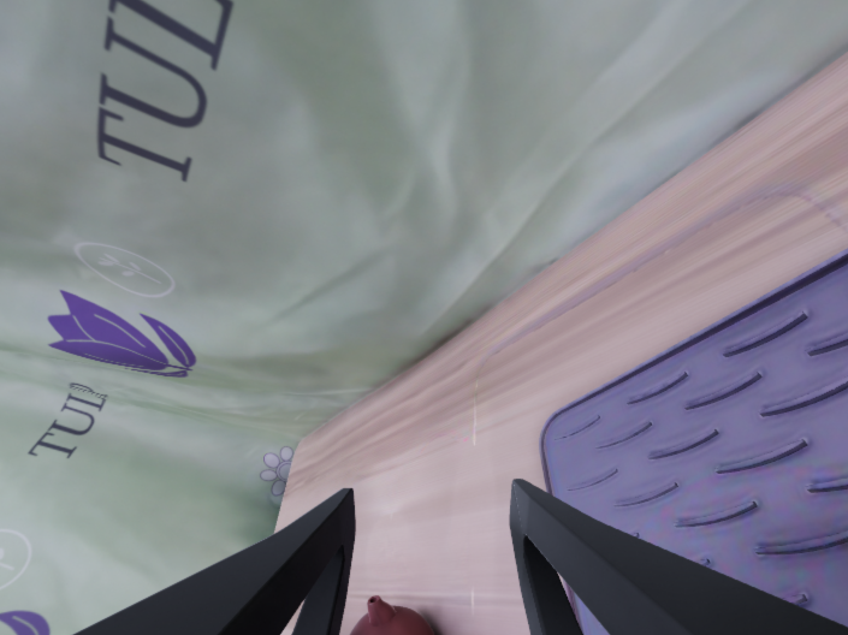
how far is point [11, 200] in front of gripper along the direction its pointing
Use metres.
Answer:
Approximately 0.195 metres.
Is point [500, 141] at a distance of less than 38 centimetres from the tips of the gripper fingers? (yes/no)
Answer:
Yes.
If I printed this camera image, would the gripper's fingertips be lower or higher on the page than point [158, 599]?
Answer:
Higher.
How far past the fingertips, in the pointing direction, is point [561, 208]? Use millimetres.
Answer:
Approximately 216 millimetres.
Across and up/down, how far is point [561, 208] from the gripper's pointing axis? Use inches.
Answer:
3.8 inches to the right, then 3.4 inches up.
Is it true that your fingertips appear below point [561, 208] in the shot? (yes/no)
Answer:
Yes.
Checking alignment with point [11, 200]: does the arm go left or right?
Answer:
Left.
